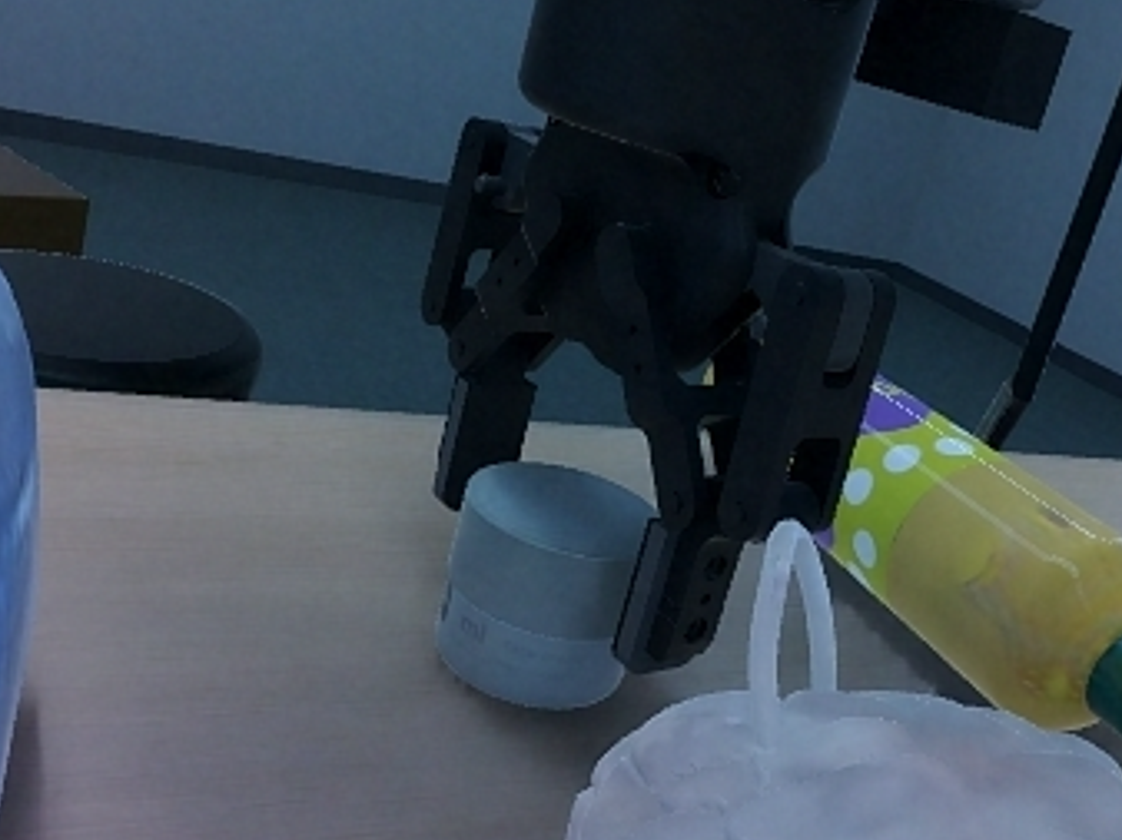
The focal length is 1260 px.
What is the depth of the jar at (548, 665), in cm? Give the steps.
True span: about 4.9 cm
Edges: (435, 624), (613, 689)
Span in pixels = sqrt((613 - 435)^2 + (689 - 624)^2) = 189 px
Depth = focal length * true span / span in pixels = 1260 * 4.9 / 189 = 32.7 cm
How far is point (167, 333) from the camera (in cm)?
117.2
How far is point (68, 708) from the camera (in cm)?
26.7
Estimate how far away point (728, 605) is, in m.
0.40
